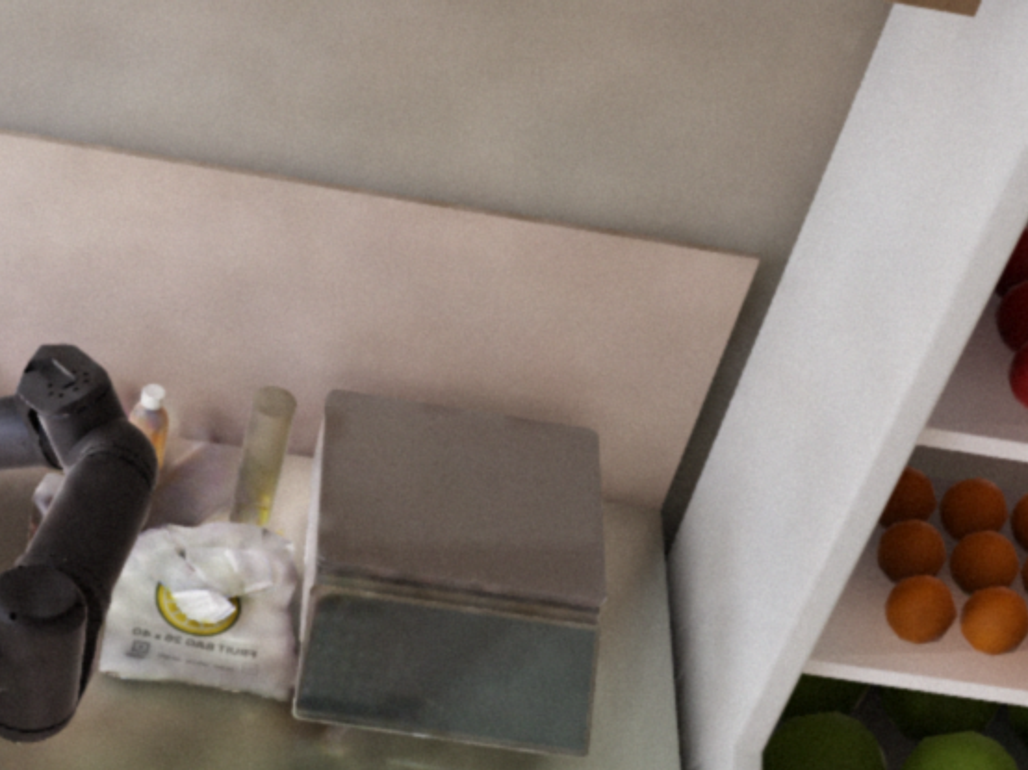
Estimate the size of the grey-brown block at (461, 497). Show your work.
Actual size ~ 33.3 cm
Opposite edges: (319, 476), (602, 518)
Size in the image = sqrt((602 - 319)**2 + (518 - 476)**2) = 286 px
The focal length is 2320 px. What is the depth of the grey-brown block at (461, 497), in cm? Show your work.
Distance = focal length * actual size / size in the image = 2320 * 33.3 / 286 = 270.1 cm
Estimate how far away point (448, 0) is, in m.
2.422
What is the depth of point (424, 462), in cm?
268.9
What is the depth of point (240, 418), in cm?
285.5
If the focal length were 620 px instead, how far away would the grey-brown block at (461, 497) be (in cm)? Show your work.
Distance = focal length * actual size / size in the image = 620 * 33.3 / 286 = 72.2 cm
